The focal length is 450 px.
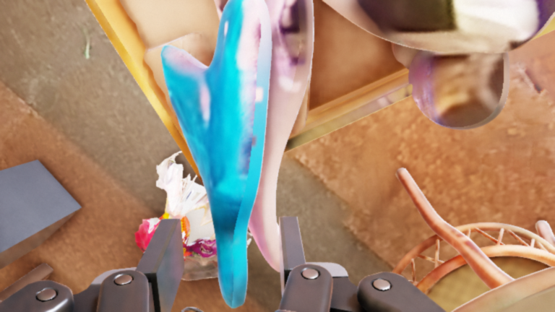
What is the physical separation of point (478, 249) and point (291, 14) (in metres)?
0.47

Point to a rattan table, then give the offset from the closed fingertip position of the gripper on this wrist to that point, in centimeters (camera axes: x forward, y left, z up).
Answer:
(527, 286), offset (16.1, -20.2, -6.5)

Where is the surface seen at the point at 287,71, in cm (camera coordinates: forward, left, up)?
(17.3, -0.4, 3.3)

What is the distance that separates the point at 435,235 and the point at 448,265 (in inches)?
3.16

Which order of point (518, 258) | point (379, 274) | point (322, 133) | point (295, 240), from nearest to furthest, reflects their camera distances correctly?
point (379, 274), point (295, 240), point (322, 133), point (518, 258)

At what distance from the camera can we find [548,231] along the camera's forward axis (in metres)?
0.80

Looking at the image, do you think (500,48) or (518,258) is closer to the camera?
(500,48)

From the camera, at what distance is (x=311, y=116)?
0.821 ft

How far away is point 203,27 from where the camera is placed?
21.4 centimetres

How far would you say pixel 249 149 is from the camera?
16.4 centimetres

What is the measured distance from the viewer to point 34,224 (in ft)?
2.54

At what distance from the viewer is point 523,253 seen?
1.969 feet

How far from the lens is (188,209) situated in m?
0.79

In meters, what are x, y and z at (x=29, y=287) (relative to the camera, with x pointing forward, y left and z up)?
(0.114, 0.063, -0.034)

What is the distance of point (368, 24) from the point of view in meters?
0.19

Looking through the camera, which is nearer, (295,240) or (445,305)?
(295,240)

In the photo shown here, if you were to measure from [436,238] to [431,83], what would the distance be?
21.73 inches
